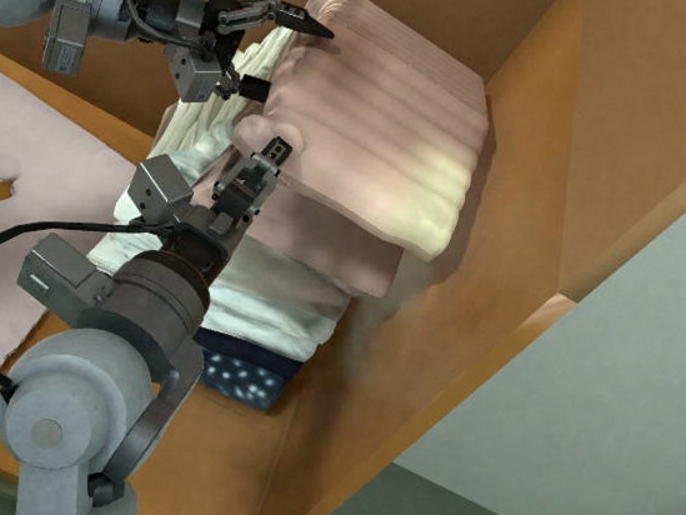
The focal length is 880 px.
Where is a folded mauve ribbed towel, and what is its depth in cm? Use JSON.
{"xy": [385, 169], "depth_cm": 82.7}
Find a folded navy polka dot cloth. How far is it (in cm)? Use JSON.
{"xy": [235, 383], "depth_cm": 111.4}
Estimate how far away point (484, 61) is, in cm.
117.0
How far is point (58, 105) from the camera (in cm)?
128.6
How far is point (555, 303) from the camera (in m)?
0.648
